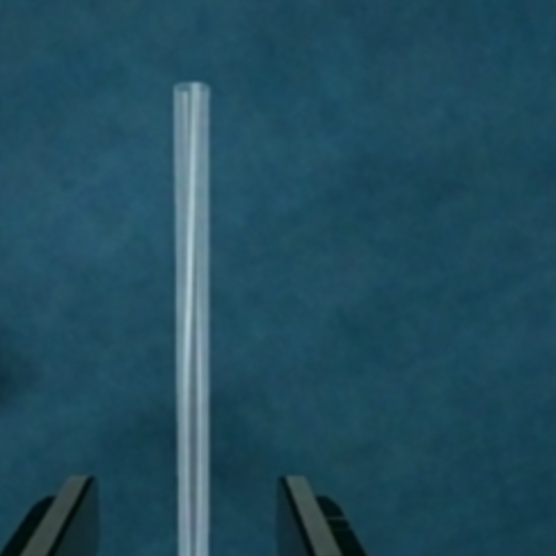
Give me the depth of the clear straw located at (195, 200). Tell me briefly.
Roughly 15.2 centimetres.

Give me the depth of the surface at (110, 424). Tell me briefly.
Roughly 16.2 centimetres.

Give me the depth of the surface at (461, 294). Tell me briefly.
Roughly 17.9 centimetres.

Give me the depth of the surface at (122, 287). Tell me briefly.
Roughly 16.0 centimetres.

Give me the depth of the surface at (435, 550). Tell me briefly.
Roughly 18.5 centimetres.

Give me the depth of the surface at (278, 332). Tell me briefly.
Roughly 17.0 centimetres.

Not the pixel distance, the real one: how far is the surface at (435, 550) from the clear straw located at (195, 200)? Tell me briefly.
Roughly 15.5 centimetres in a straight line.

